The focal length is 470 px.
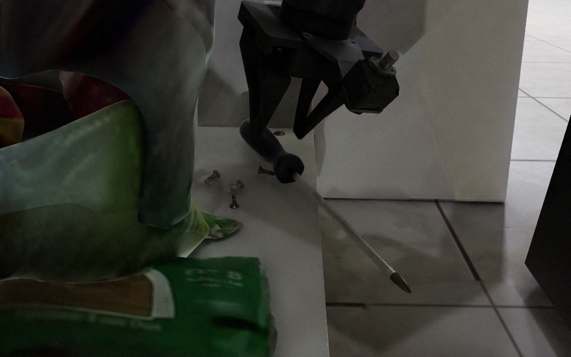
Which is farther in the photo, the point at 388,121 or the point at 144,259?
the point at 388,121

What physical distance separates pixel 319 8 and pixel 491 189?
1.673ft

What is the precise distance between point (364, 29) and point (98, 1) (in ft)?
1.800

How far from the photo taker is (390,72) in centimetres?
29.5

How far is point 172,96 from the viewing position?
19.8 centimetres

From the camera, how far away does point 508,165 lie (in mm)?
710

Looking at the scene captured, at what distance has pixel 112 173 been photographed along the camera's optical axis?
238 mm

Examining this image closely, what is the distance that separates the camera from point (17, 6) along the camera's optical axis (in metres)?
0.165

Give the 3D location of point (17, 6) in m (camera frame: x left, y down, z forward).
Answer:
(0.094, -0.060, 0.165)

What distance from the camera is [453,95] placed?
688 mm

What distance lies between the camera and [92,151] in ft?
0.757

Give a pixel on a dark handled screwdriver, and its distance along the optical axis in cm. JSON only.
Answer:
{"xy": [284, 165], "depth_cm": 39.3}

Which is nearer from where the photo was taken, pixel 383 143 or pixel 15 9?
pixel 15 9

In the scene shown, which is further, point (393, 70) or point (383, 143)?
point (383, 143)

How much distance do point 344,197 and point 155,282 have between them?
0.505 meters

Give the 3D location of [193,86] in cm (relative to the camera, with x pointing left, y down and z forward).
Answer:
(3.8, -3.9, 19.8)

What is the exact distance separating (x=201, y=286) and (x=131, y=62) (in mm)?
120

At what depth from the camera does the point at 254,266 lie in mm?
283
